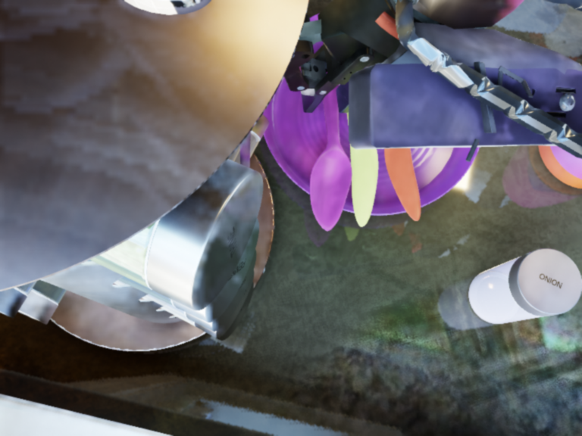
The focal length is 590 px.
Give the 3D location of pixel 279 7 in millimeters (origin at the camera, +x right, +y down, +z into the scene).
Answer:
(-3, -51, 144)

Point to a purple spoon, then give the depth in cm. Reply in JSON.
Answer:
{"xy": [323, 182], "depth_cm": 46.1}

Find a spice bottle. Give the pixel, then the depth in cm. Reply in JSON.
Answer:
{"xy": [492, 294], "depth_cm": 42.1}

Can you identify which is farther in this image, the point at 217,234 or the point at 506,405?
the point at 506,405

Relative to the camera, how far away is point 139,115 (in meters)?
0.13

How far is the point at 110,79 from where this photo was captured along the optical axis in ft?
0.43

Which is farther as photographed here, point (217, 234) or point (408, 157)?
point (408, 157)

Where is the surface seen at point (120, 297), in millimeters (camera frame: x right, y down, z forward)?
(-72, 34, 251)

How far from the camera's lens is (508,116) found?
276mm

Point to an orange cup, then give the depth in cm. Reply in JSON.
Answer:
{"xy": [549, 163], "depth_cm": 49.6}

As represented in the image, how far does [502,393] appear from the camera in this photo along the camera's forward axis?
0.45m

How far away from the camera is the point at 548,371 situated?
1.510ft

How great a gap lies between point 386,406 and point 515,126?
0.25m

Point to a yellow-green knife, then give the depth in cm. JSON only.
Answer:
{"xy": [360, 178], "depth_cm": 46.5}

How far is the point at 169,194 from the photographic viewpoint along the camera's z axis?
0.13 meters

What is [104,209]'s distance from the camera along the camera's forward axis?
129 millimetres

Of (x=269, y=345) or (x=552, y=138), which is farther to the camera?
(x=269, y=345)

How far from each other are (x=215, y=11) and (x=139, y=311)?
0.713 feet

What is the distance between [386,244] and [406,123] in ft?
0.72

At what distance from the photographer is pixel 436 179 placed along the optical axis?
0.49 m

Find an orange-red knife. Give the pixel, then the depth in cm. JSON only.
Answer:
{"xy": [403, 171], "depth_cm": 46.9}

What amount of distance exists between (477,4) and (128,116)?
20.0 centimetres
